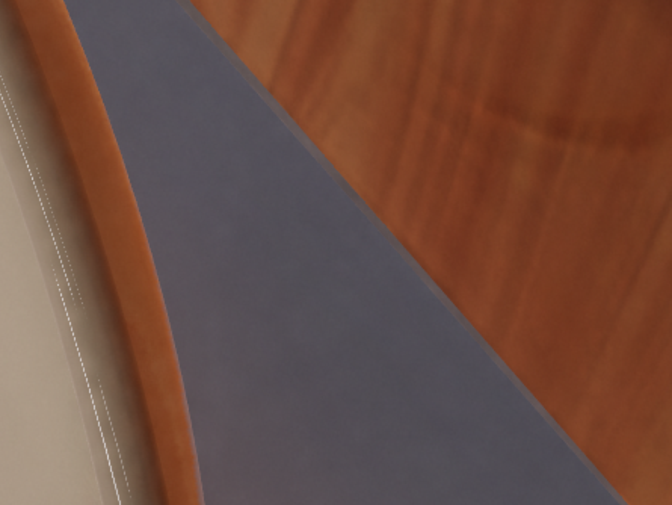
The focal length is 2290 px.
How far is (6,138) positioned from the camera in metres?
0.121

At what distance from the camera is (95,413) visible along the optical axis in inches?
4.82

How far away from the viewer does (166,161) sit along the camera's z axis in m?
0.531

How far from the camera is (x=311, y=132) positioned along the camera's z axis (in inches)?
16.85

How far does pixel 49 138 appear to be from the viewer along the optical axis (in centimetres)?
12.1

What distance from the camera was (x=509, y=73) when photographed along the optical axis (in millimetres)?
370

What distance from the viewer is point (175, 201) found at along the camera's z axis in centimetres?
52.3

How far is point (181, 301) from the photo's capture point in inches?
19.82

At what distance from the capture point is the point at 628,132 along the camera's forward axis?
35.0cm
